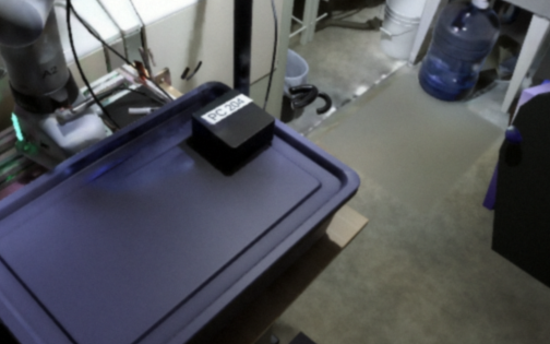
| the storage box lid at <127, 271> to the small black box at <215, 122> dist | 0.31 meters |
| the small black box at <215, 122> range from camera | 1.00 meters |
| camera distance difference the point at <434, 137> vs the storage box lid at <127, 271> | 1.61 meters |
